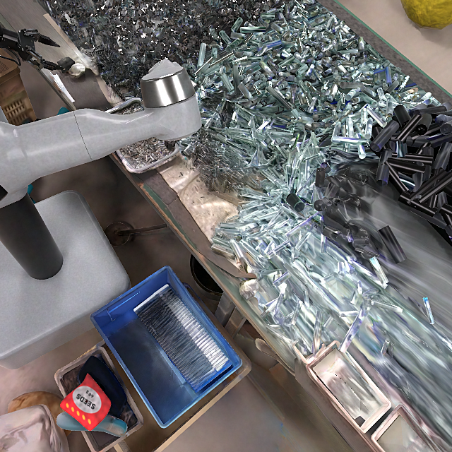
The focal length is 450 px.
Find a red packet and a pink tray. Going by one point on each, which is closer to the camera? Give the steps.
Red packet: pixel (85, 399), depth ≈ 130.8 cm
Pink tray: pixel (354, 400), depth ≈ 116.8 cm
Compare the depths: 116.8 < 130.8
Closer: pink tray
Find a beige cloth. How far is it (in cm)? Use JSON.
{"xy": [186, 187], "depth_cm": 139.5}
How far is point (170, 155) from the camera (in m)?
1.42
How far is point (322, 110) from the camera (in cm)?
153.5
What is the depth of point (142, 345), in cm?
149.0
